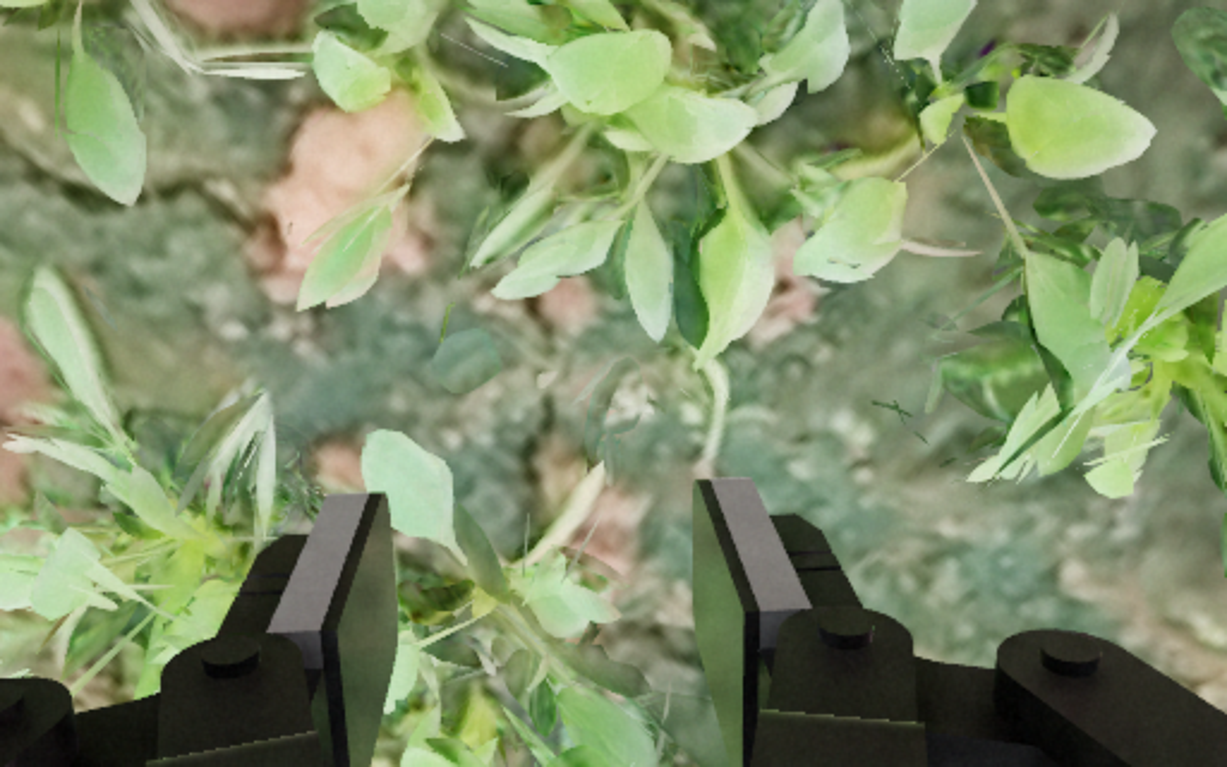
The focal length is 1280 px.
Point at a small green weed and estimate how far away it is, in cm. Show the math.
Position in the image: (413, 511)
Endpoints: (402, 434), (402, 534)
Span in pixels = 534 − 434 = 100 px
Real span ≈ 2.0 cm
Depth = focal length × real span ÷ span in pixels = 1280 × 2.0 ÷ 100 = 25.6 cm
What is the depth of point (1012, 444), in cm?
23.3
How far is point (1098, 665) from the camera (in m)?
0.110
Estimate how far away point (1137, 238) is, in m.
0.259
